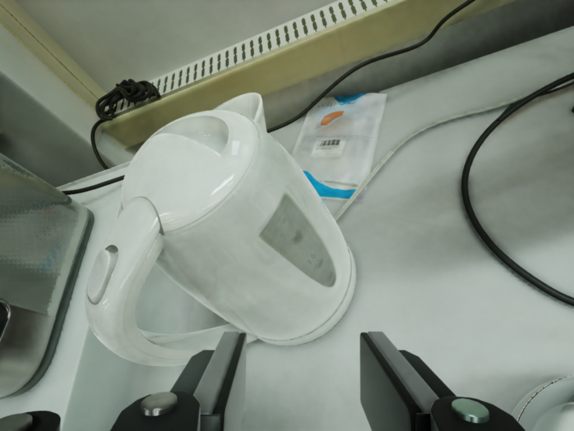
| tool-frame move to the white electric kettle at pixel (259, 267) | Left: 2.3 centimetres, up: 1.6 centimetres, forward: 11.5 centimetres. |
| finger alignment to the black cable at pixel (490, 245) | Right: 20.9 centimetres, up: 2.6 centimetres. |
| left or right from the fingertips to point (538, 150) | Right. |
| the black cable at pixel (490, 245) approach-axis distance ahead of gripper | 22.9 centimetres. |
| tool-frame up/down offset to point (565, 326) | Down: 4.4 centimetres. |
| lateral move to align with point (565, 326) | Right: 24.4 centimetres. |
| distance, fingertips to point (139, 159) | 17.6 centimetres. |
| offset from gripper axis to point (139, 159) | Left: 10.4 centimetres, up: 8.9 centimetres. |
